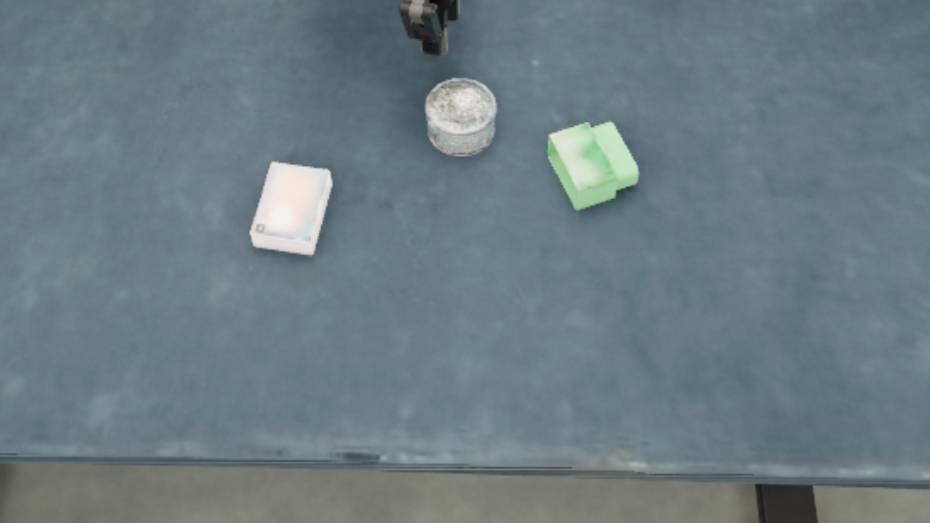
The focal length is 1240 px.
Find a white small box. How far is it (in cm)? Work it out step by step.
Location: (289, 189)
Edges: (279, 250), (302, 166)
Span in the image = √((302 − 279)² + (250 − 166)²) = 87 px
Physical span ≈ 7.6 cm
Distance = focal length × physical span ÷ span in the image = 1240 × 7.6 ÷ 87 = 108.3 cm
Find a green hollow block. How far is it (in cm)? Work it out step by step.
Location: (598, 177)
Edges: (575, 126), (611, 198)
Span in the image = √((611 − 575)² + (198 − 126)²) = 80 px
Physical span ≈ 6.8 cm
Distance = focal length × physical span ÷ span in the image = 1240 × 6.8 ÷ 80 = 105.4 cm
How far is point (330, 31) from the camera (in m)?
1.173
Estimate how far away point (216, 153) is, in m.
1.104
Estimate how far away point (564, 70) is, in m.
1.130
